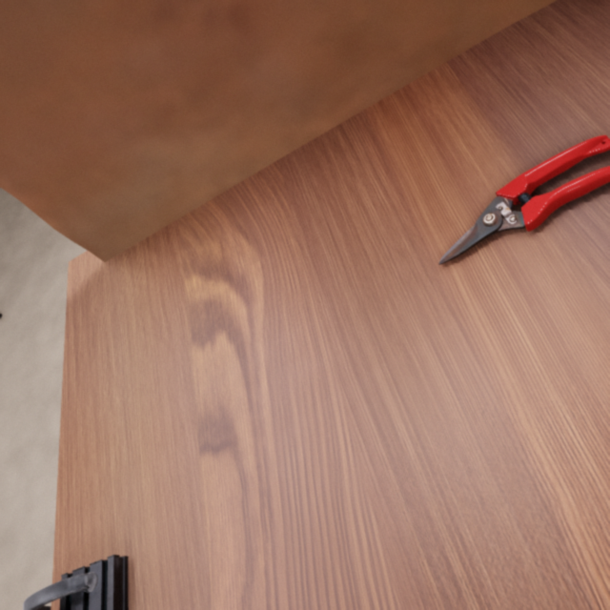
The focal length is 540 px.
The direct distance between the red pruning shears located at x=564, y=194 and the spot at x=332, y=50 works out to 0.285 m.
Comparing the red pruning shears located at x=564, y=194 and the spot at x=397, y=98, the more distant object is the spot at x=397, y=98.
The spot at x=226, y=132 has a depth from the camera of 0.617 m.
Relative to the camera, the spot at x=332, y=50 sits at a depth of 0.569 m.
Of the two, the spot at x=6, y=132 and the spot at x=437, y=533, the one nearest the camera is the spot at x=437, y=533.
The camera sees the spot at x=524, y=547 at a depth of 0.353 m.
A straight line from the spot at x=6, y=132 to the spot at x=437, y=533 would be 0.556 m long.
